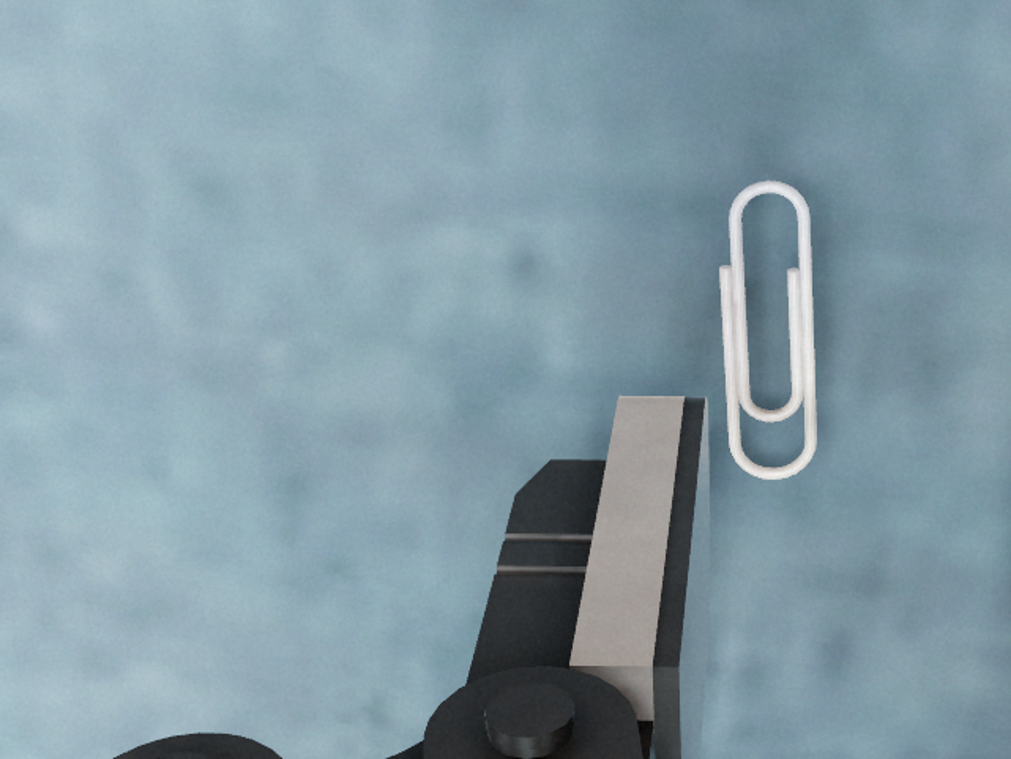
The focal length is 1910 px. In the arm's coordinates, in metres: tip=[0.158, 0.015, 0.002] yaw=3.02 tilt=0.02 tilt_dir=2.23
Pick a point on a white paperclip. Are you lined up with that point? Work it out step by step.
White paperclip: pixel (734, 346)
Going straight down, the gripper lands at: (864, 408)
Offset right in the picture ~ -0.011 m
Offset up in the picture ~ 0.007 m
Picture right, in the arm's axes = (cos(yaw), sin(yaw)) = (cos(3.02), sin(3.02)) = (-0.993, 0.121)
Picture up, in the arm's axes = (-sin(yaw), cos(yaw)) = (-0.121, -0.993)
Move = offset right * picture right + offset up * picture up = -0.011 * (-0.993, 0.121) + 0.007 * (-0.121, -0.993) = (0.010, -0.008) m
New position = tip + move = (0.158, 0.015) + (0.010, -0.008) = (0.168, 0.007) m
Length of the move = sqrt(0.010**2 + (-0.008)**2) = 0.013 m
Lined up (within 0.02 m)? 0.013 < 0.02, so yes
